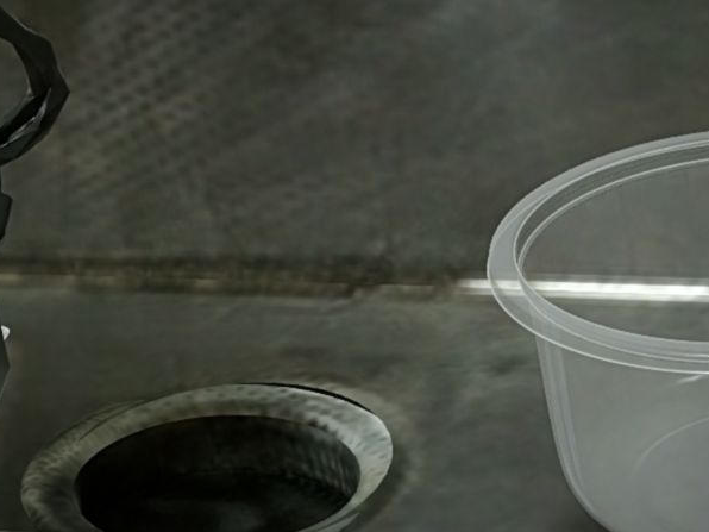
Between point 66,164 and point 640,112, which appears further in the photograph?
point 66,164

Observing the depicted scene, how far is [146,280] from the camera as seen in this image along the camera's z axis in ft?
2.990

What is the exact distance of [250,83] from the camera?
871mm

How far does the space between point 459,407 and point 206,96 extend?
13.7cm

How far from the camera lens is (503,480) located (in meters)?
0.777

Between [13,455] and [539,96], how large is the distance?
0.192 m

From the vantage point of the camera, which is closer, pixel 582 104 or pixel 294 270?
pixel 582 104

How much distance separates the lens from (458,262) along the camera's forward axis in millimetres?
878

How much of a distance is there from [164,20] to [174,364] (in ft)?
0.354

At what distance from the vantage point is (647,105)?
2.738ft

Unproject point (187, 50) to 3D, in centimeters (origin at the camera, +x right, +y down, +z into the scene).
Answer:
(-5.3, -6.8, 87.2)

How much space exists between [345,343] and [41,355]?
0.324 feet

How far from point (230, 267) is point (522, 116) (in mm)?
117

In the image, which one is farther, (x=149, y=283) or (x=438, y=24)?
(x=149, y=283)

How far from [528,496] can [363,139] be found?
0.499ft

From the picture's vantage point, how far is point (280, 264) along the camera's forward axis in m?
0.898

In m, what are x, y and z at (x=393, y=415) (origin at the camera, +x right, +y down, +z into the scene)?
(0.011, 0.044, 0.819)

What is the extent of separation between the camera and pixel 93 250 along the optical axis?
0.917 meters

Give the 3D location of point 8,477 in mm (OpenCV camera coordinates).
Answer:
(-101, 62, 812)

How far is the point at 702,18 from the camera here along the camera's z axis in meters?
0.817

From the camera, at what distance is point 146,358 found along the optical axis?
870 millimetres
